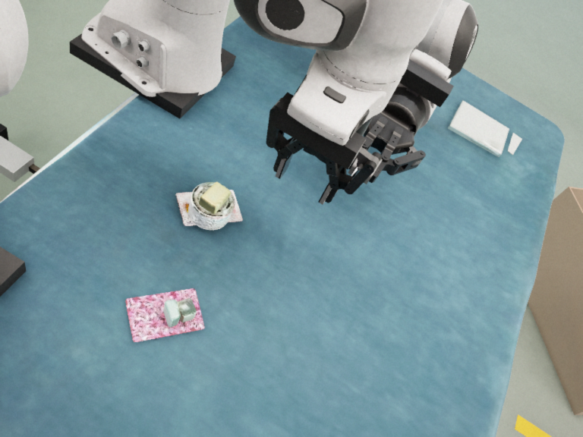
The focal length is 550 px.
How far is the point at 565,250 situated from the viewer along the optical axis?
170.5cm

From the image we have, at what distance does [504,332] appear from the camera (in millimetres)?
816

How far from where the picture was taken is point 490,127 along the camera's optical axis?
3.544 ft

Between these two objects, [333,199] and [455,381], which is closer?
[455,381]

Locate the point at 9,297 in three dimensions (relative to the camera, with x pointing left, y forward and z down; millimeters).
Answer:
(320, 627, 89)

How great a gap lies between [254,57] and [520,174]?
1.776ft

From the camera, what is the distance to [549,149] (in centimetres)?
111.6

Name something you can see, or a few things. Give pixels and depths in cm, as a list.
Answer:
- yellow block (209, 197): 72.2 cm
- round tin (205, 223): 74.1 cm
- joined rounded blocks (184, 314): 65.5 cm

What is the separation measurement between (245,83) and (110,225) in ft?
1.211

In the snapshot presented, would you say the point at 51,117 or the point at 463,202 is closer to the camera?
the point at 463,202

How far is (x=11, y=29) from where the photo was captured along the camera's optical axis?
351 millimetres

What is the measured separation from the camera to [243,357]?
0.671 meters

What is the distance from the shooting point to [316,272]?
2.538 ft

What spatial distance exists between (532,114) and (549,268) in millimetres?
774

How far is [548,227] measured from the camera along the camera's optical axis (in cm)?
177.4

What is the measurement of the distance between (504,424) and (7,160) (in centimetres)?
143.1

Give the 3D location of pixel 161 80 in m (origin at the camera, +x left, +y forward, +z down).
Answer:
(0.196, 0.831, -0.207)

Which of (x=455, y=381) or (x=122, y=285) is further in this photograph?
(x=455, y=381)
